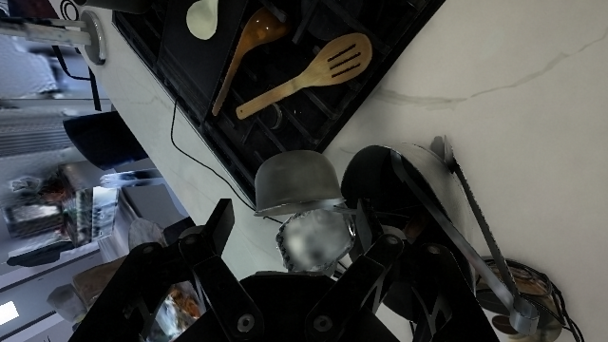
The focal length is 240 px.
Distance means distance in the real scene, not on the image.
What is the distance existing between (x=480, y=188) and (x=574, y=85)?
0.141 m

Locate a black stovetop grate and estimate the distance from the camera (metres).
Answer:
[352, 90], 0.374 metres

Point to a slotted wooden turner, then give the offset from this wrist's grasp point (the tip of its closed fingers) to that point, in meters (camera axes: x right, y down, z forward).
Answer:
(312, 74), offset (0.019, -0.176, 0.206)

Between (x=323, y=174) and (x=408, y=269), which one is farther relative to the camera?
(x=323, y=174)

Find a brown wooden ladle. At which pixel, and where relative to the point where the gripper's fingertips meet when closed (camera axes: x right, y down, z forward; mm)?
(264,32), offset (-62, -260, 236)

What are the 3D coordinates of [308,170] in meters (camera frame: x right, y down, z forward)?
(0.003, 0.000, 0.152)

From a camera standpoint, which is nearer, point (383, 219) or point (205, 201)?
point (383, 219)

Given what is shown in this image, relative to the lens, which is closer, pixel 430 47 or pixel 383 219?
pixel 430 47

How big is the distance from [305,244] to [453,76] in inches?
11.11

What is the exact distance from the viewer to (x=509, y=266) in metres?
0.313

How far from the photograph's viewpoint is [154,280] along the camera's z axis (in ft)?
0.392

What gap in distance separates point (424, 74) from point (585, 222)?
25.3cm

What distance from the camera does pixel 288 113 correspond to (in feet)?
1.430

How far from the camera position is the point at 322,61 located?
37.0 cm

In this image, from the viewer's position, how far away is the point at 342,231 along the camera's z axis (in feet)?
0.895

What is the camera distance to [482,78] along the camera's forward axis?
0.294 m

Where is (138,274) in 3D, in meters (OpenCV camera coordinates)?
(-0.071, 0.044, 0.103)

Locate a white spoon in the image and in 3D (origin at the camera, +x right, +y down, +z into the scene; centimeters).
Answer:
(204, 16), at (-20.5, -31.9, 49.5)

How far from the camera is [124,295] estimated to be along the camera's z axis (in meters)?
0.093

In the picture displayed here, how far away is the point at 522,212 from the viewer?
0.303 meters

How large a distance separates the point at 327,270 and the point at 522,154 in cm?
35.7
